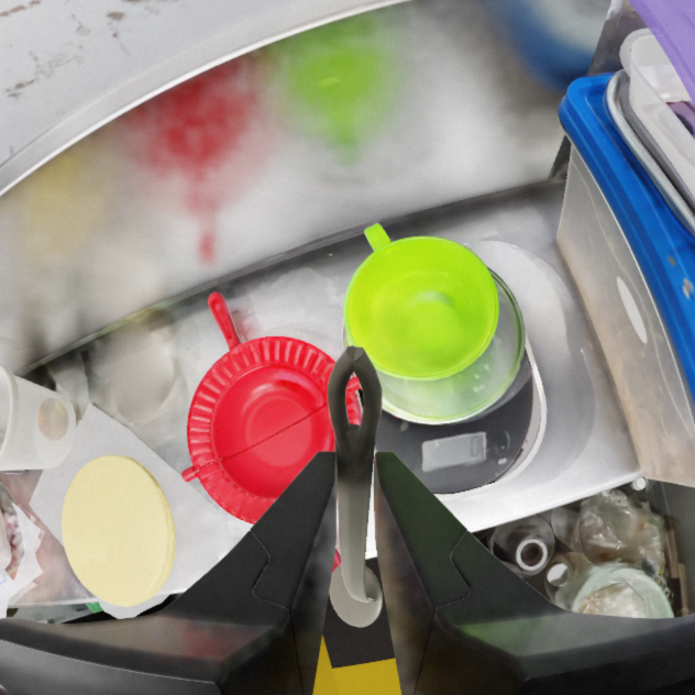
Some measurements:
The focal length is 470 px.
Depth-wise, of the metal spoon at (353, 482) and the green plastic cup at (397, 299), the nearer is the metal spoon.
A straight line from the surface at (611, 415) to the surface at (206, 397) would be 36.8 centimetres long.
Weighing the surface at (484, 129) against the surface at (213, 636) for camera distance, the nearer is the surface at (213, 636).
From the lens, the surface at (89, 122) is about 20.4 centimetres away.
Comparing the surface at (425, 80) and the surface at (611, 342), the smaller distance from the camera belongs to the surface at (425, 80).
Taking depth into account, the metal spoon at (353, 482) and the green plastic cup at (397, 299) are 29.2 centimetres apart.
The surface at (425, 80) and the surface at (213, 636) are 28.8 centimetres apart.
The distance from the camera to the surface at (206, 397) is 41.2 centimetres.
